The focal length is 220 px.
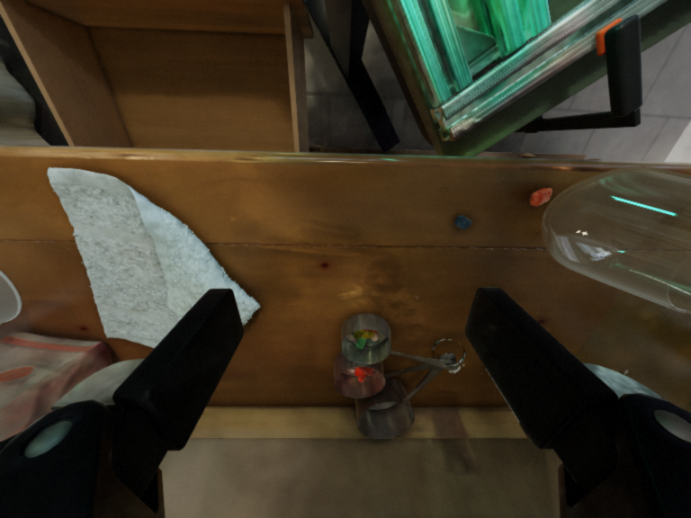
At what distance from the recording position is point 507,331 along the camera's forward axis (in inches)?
2.41

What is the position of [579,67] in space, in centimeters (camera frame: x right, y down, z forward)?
(25.8, -21.0, 24.5)

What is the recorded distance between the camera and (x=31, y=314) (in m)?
0.278

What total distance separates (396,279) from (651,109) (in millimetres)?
1515

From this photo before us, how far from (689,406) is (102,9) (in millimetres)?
1293

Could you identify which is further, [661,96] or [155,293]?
[661,96]

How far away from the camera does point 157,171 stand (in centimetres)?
20.1

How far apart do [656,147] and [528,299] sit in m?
1.459

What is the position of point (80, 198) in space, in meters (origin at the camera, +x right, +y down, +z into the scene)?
(-0.247, -0.057, 0.207)

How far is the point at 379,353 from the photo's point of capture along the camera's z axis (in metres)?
0.291

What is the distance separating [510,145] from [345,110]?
733mm

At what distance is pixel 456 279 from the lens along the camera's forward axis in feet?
0.852

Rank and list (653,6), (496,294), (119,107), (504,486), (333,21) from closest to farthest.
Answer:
(496,294) → (653,6) → (504,486) → (333,21) → (119,107)

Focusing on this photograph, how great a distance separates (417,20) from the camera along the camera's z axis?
0.199 metres

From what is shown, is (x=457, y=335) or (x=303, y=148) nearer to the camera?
(x=457, y=335)

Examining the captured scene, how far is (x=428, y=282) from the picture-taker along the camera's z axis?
26.2 cm

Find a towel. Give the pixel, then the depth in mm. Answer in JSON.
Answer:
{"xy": [152, 249], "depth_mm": 233}

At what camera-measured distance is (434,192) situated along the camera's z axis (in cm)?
21.2
